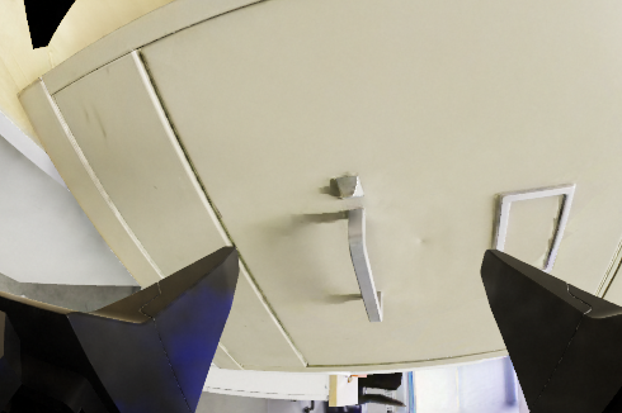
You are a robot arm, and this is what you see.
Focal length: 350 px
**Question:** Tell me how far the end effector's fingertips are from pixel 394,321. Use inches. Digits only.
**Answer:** 7.8

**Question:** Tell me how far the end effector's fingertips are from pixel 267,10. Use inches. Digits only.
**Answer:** 4.8

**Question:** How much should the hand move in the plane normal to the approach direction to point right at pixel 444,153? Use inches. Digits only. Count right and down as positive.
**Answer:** [2.0, -0.8]

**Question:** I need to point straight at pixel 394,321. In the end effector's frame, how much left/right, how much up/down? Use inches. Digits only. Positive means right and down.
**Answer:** [1.7, 5.6]

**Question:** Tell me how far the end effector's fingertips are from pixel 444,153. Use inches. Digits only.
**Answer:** 3.8

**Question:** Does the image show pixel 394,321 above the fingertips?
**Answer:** no

